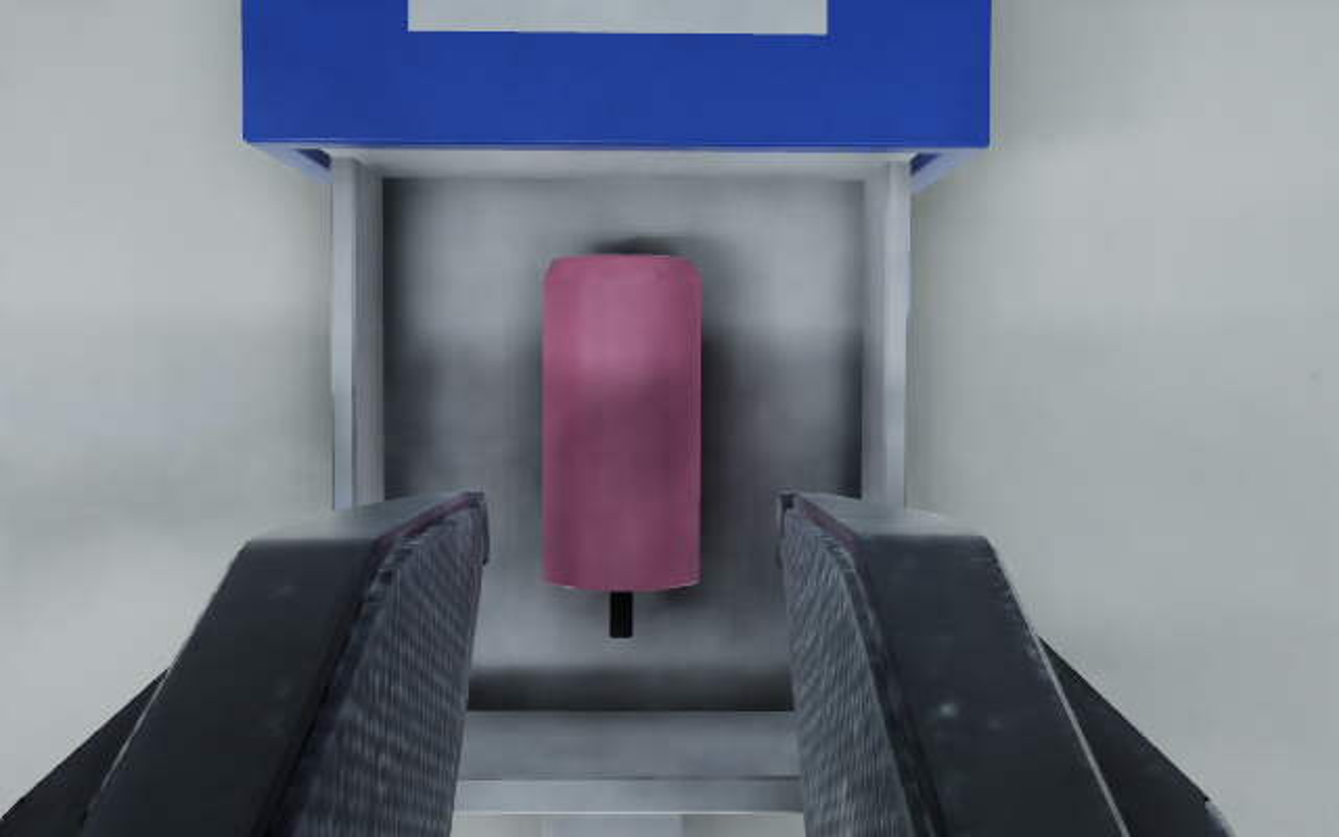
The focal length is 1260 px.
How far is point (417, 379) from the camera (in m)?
0.113
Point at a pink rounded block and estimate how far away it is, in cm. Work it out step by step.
Location: (620, 540)
Edges: (621, 255), (621, 638)
Size in the image = 638 - 255 = 383 px
Actual size ~ 3.2 cm
Depth = focal length * actual size / size in the image = 1260 * 3.2 / 383 = 10.5 cm
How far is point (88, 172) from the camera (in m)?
0.122
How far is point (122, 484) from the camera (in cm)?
12.3
